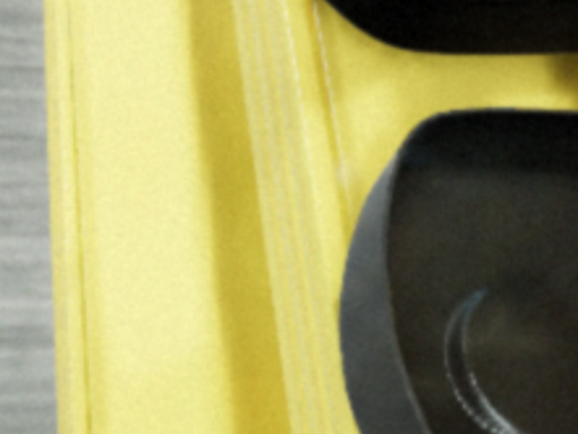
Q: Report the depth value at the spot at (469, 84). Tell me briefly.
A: About 17.7 in from the camera.
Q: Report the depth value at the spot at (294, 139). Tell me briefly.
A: About 16.5 in from the camera.
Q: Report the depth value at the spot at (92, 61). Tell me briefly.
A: About 36.0 in from the camera.
